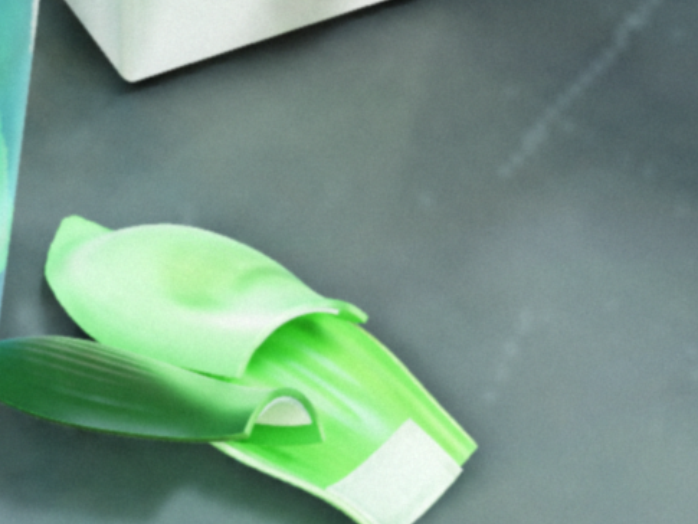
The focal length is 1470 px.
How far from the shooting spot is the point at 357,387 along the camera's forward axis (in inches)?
8.93

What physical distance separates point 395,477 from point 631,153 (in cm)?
9.1

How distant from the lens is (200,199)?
261 millimetres

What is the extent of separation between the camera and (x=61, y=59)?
0.934ft

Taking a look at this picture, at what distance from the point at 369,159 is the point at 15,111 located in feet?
0.327

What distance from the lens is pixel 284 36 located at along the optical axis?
29.4 cm

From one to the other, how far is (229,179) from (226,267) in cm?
4.7

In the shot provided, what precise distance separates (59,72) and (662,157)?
0.380 feet

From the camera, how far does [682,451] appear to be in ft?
0.754

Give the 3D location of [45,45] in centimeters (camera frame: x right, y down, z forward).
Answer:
(-5.9, -4.2, 28.7)

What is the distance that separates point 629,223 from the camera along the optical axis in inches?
10.37

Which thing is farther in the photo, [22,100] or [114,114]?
[114,114]

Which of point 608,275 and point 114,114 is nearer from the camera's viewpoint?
point 608,275

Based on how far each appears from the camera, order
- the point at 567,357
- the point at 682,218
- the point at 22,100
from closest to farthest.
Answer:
the point at 22,100, the point at 567,357, the point at 682,218

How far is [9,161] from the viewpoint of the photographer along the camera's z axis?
189mm

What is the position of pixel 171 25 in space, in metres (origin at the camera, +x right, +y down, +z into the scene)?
(-0.032, -0.043, 0.270)

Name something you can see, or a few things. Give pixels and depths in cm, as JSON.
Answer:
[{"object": "husk leaf", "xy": [235, 285], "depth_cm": 21.7}]

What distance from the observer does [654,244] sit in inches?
10.25
